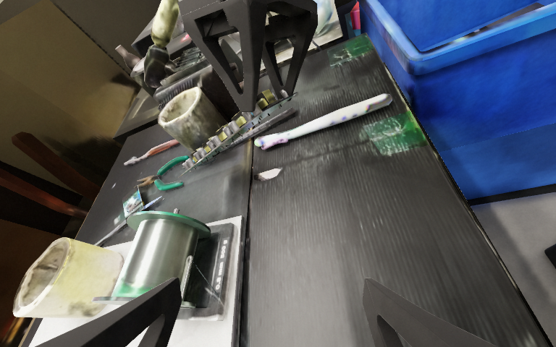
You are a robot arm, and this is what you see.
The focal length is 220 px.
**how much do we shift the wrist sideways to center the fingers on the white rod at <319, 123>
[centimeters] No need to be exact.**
6 right

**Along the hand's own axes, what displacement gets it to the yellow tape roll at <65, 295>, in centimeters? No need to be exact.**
26 left, 13 down, 14 forward

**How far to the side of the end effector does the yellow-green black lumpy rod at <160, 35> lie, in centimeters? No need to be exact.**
19 left

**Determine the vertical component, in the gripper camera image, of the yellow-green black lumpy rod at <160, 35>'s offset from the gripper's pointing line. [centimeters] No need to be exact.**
20 up

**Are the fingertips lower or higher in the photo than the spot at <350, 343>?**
higher

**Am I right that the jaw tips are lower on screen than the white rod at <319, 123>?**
yes

